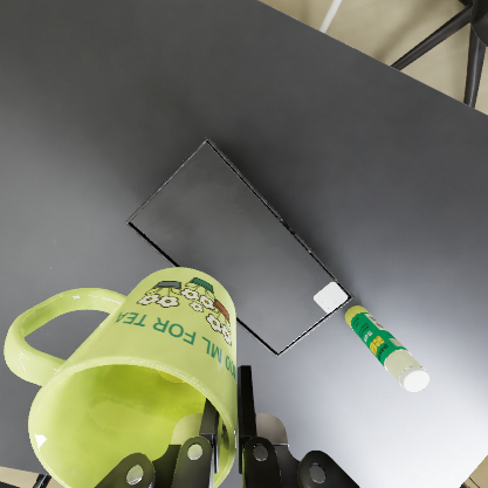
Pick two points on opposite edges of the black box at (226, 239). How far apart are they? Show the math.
Real span ≈ 19.2 cm
Endpoints: (168, 181), (312, 326)
Apparent span = √((312 - 168)² + (326 - 181)²) = 204 px
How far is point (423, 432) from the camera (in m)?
0.402
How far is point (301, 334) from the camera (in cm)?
24.9
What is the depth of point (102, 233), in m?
0.287
